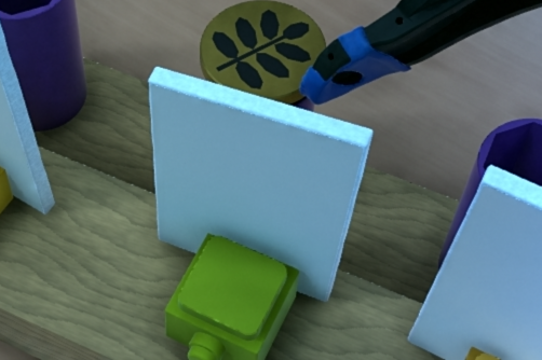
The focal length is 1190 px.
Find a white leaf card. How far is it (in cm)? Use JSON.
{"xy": [240, 179], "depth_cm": 33.9}
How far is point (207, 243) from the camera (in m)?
0.369
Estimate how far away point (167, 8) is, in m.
0.492
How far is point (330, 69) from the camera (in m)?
0.345
